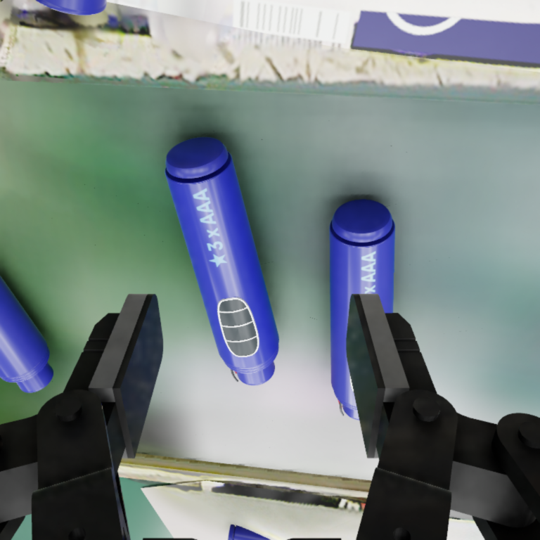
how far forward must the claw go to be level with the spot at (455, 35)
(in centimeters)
9.9
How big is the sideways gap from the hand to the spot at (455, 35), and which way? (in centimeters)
right 7.3
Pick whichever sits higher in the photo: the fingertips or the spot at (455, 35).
the spot at (455, 35)
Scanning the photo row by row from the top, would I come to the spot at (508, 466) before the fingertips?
no
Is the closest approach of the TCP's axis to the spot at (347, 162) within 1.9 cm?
no
